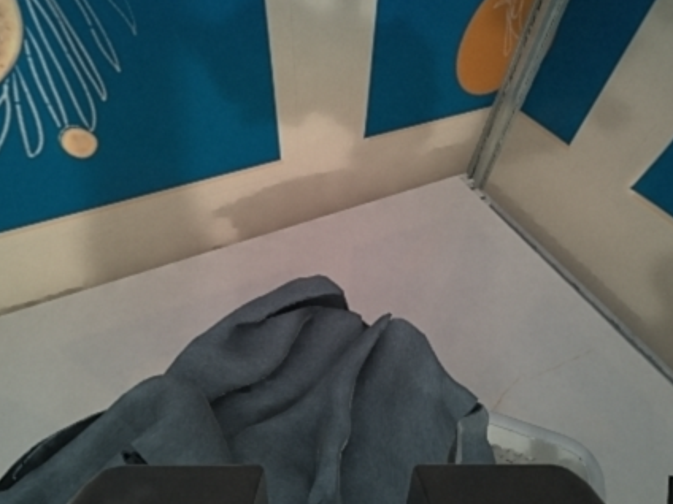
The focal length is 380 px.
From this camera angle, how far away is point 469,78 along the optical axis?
0.606 m

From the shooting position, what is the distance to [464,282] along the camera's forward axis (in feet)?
1.892

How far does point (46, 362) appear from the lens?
1.543 feet

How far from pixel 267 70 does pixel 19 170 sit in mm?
291

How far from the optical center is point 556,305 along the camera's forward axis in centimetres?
55.5

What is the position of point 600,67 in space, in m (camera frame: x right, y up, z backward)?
(0.348, 0.239, -0.535)

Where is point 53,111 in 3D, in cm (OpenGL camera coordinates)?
(-28.5, 13.7, -39.5)

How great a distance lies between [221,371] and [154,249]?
0.447 m

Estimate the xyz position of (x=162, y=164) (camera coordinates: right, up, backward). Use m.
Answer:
(-0.215, 0.105, -0.483)

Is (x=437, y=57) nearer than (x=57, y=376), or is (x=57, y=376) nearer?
(x=57, y=376)

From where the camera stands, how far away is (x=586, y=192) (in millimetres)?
596

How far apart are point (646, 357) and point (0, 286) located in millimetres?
907

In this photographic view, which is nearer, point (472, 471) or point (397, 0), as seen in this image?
point (472, 471)

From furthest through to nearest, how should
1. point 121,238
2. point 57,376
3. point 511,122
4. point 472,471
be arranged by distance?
point 511,122 > point 121,238 > point 57,376 > point 472,471

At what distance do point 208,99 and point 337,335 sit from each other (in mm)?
352

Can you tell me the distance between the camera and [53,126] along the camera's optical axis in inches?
15.88

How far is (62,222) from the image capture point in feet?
1.564

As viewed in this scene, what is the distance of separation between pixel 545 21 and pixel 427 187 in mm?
281

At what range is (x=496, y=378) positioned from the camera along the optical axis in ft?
1.563

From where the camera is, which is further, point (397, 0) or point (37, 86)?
point (397, 0)

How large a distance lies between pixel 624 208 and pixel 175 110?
60.3 centimetres

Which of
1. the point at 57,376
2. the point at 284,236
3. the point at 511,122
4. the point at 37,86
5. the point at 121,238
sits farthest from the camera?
the point at 511,122

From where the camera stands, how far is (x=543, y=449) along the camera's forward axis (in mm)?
327
